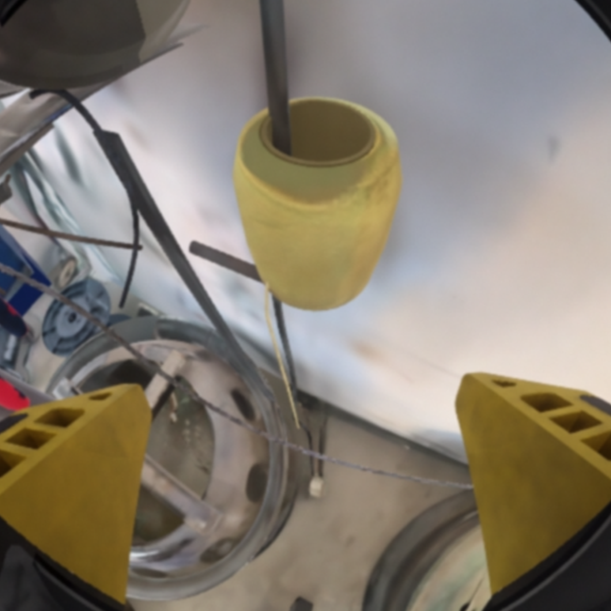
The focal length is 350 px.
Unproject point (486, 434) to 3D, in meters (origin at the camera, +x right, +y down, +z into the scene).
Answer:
(0.048, 0.034, 0.080)

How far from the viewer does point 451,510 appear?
2.436 ft

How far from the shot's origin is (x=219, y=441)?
0.59 metres

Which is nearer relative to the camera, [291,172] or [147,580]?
[291,172]

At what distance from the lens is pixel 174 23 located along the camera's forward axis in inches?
5.34

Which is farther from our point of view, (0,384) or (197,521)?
(197,521)

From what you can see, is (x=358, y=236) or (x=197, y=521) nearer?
(x=358, y=236)

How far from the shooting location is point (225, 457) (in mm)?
578

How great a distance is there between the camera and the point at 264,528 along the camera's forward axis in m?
0.54

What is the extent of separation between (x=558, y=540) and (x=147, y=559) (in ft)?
2.27

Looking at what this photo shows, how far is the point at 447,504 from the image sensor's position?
76.4cm

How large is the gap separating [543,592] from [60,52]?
0.17 meters

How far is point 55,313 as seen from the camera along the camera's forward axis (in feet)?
2.92

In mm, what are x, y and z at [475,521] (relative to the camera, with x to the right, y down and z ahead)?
(338, 425, 548)

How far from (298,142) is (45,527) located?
171 millimetres

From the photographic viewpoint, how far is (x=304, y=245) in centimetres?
14.0

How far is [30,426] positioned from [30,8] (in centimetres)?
13.7
